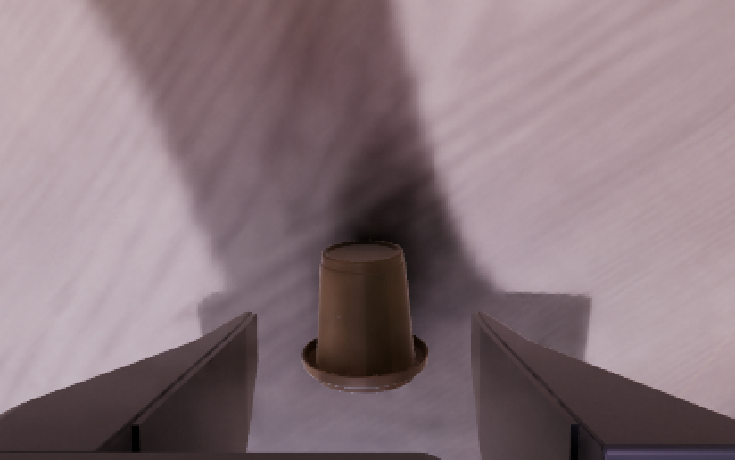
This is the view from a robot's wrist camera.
| camera-to-brown coffee capsule at 380,339 distance | 0.169m. |
| straight-line distance the spot at 589,307 to the brown coffee capsule at 380,339 | 0.060m. |
| point-to-point distance the spot at 701,186–the spot at 635,361 | 0.053m. |
| the spot at 409,188 z distance from camera | 0.177m. |
| spatial distance the spot at 409,188 to the spot at 370,296 | 0.029m. |
| range to the spot at 555,168 | 0.174m. |
